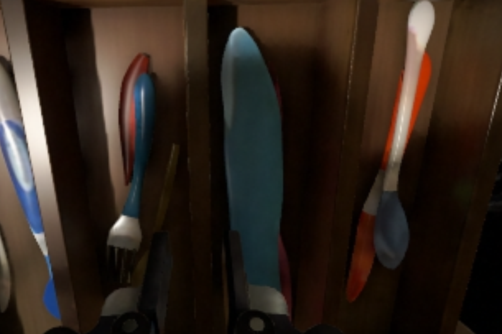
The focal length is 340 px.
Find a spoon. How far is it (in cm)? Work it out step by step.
Location: (395, 242)
Edges: (387, 268), (418, 0)
Span in pixels = sqrt((418 - 387)^2 + (268 - 0)^2) = 270 px
Real span: about 14.4 cm
Distance from the camera = focal length * real span / span in pixels = 340 * 14.4 / 270 = 18.1 cm
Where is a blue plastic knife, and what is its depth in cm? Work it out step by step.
Location: (255, 132)
Edges: (225, 161), (282, 159)
Span in pixels = sqrt((282 - 225)^2 + (161 - 159)^2) = 57 px
Real span: about 3.0 cm
Distance from the camera = focal length * real span / span in pixels = 340 * 3.0 / 57 = 17.9 cm
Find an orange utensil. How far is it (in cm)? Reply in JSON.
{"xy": [361, 265], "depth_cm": 20.7}
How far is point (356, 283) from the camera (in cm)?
21.0
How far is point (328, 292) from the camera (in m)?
0.183
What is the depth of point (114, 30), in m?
0.173
